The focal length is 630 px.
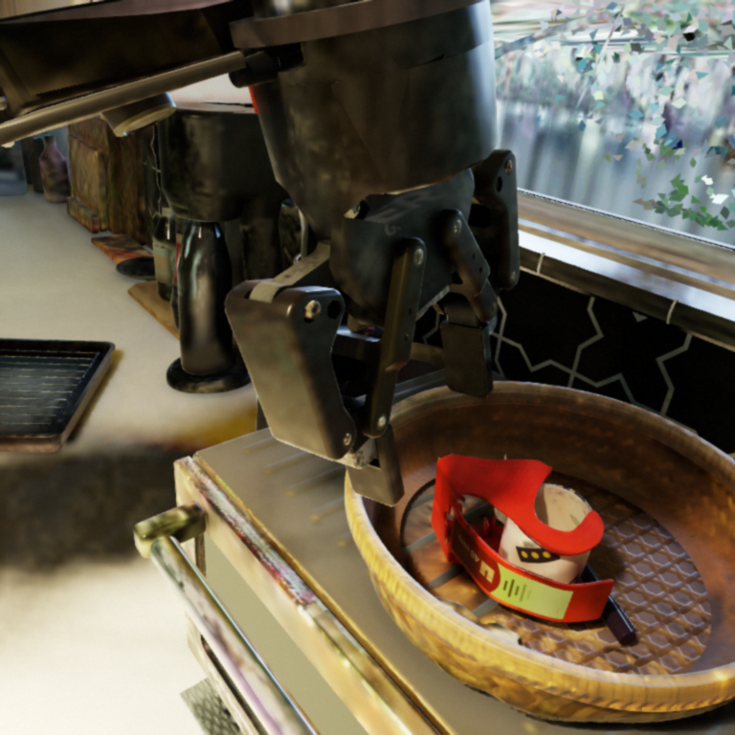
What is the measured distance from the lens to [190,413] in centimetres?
96.6

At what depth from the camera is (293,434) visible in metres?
0.203

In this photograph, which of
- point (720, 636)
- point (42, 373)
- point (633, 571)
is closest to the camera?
point (720, 636)

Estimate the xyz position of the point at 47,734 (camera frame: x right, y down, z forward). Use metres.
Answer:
(-0.264, 0.302, 0.520)

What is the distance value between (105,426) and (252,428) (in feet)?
0.689

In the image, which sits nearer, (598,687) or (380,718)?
(598,687)

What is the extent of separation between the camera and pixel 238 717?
0.473 m

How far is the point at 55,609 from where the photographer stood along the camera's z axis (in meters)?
0.630

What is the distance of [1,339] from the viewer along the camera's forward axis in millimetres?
1066

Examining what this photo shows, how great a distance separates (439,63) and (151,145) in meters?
1.495

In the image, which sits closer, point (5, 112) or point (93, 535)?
point (5, 112)

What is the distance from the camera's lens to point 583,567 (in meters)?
0.327

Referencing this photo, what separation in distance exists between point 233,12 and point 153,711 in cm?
55.6

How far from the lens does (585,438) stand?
0.464 metres

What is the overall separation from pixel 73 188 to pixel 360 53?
1.953 metres

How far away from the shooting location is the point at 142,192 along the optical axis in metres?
1.583

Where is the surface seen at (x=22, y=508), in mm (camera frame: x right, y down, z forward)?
(-412, 169, 753)

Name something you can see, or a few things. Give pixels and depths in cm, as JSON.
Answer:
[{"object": "red tape dispenser", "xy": [528, 575], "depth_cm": 30.8}]
